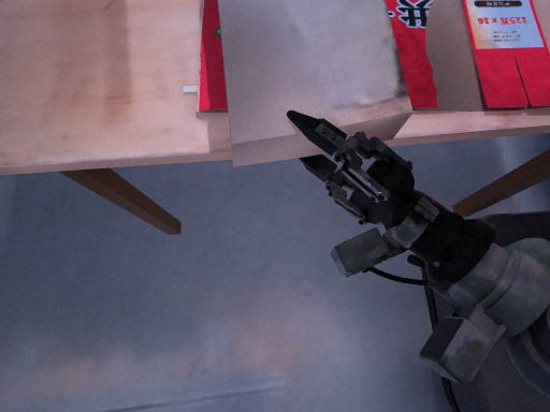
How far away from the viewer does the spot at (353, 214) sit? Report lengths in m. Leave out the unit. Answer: 0.335
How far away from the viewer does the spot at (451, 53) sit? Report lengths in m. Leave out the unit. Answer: 0.419
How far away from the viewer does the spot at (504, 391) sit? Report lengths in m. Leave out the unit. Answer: 0.721
